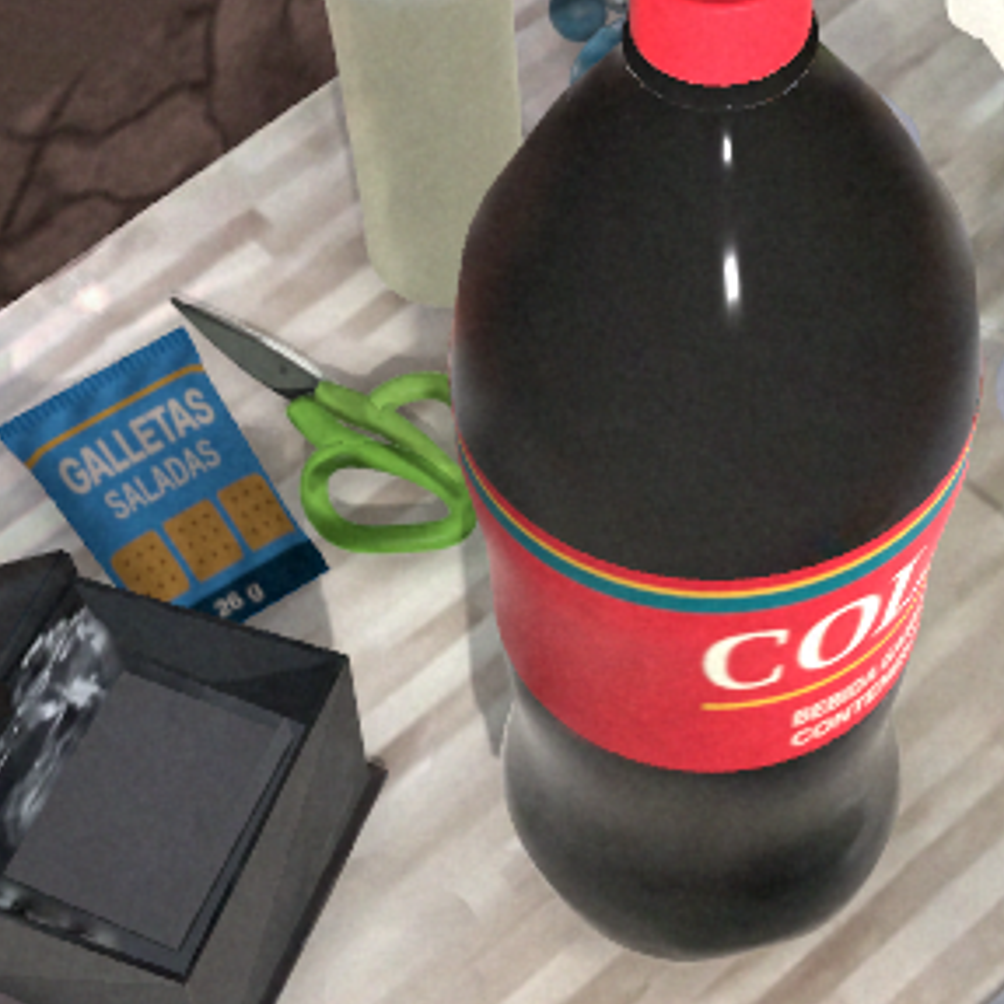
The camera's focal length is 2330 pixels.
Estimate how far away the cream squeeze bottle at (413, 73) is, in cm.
69.4
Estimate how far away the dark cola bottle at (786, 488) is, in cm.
45.5
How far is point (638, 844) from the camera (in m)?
0.57
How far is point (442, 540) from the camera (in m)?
0.71
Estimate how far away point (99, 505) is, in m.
0.73
